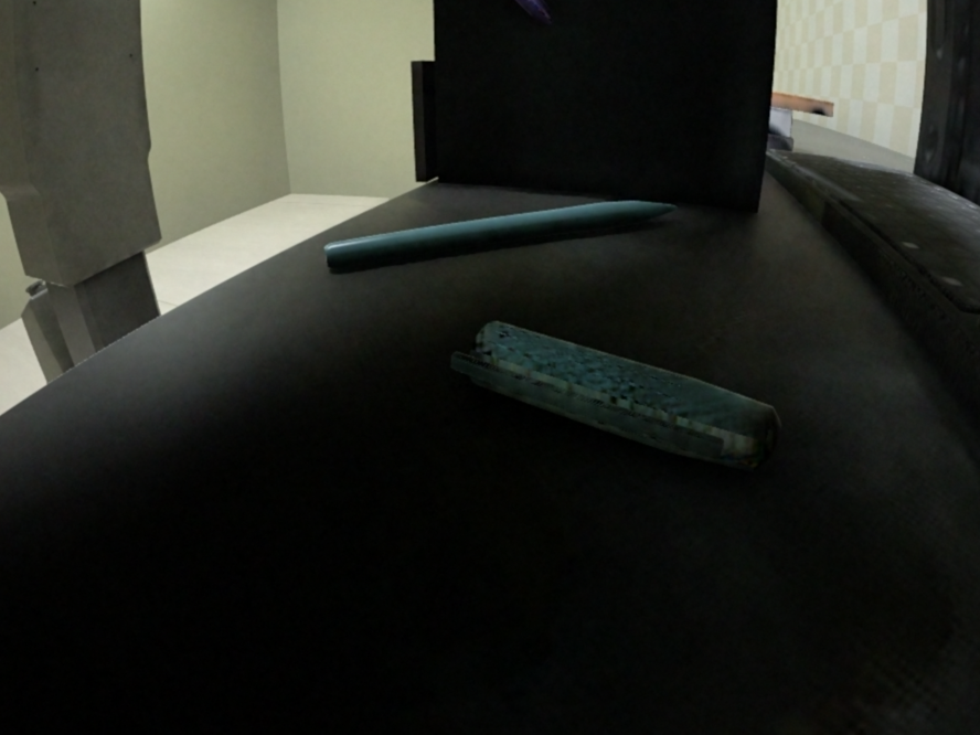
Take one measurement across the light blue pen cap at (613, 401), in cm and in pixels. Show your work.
Actual size ≈ 1.1 cm
Edges: (604, 430), (627, 359)
Apparent size = √((627 − 604)² + (430 − 359)²) = 75 px
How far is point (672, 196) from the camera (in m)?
0.208
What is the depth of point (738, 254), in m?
0.150
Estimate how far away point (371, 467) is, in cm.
6.8
